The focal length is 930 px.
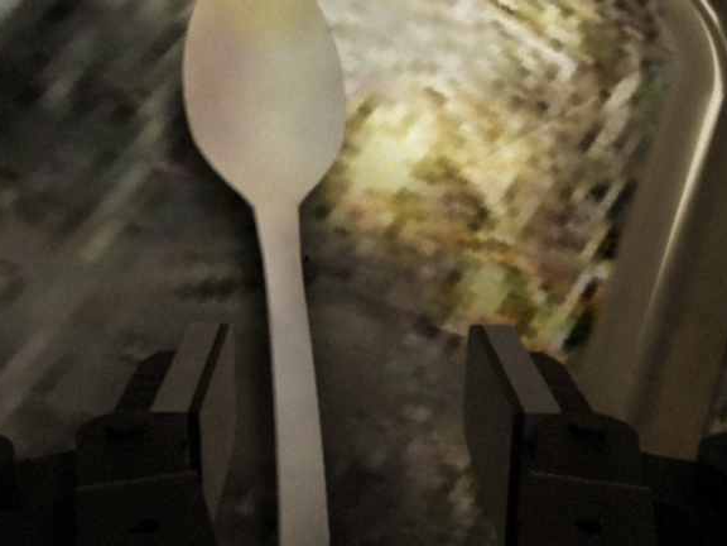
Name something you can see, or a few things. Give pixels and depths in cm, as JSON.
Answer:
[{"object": "white spoon", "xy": [274, 53], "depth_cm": 19.0}]

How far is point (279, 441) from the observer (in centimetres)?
17.1

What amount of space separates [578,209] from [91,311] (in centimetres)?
10.9

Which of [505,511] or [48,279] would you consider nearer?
[505,511]

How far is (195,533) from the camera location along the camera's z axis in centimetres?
8.5

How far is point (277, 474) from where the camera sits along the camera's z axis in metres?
0.172

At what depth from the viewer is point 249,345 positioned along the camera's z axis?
0.596 ft

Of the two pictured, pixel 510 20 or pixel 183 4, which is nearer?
pixel 183 4

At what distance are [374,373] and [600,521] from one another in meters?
0.103

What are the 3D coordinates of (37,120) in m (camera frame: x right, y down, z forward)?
(-0.061, -0.029, 0.175)

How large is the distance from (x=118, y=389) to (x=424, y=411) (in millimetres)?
61

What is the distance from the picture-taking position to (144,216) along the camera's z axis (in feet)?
0.587

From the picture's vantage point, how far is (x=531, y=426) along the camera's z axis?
0.406ft

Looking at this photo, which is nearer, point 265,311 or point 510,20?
point 265,311

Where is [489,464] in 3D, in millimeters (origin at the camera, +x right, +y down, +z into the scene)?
(19, 29, 140)

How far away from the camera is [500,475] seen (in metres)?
0.132

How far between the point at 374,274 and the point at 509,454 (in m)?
0.073

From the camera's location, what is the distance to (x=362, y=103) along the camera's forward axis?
0.651ft
